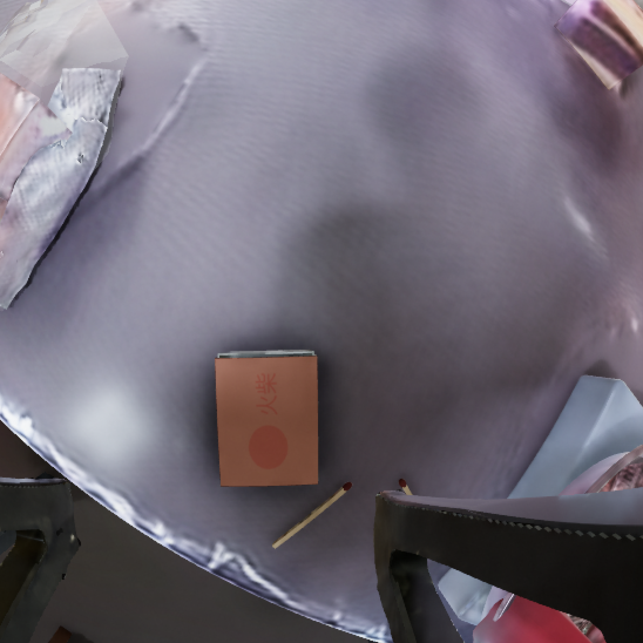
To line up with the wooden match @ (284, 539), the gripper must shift right.
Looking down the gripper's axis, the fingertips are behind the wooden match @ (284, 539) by 7.3cm.
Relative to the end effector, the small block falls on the right.
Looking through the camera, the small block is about 12.6cm away.
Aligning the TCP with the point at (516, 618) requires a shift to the right.
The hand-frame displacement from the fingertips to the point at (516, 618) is 9.5cm to the right, 6.4cm down and 1.9cm forward.
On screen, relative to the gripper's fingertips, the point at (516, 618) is lower.
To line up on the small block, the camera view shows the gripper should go up.
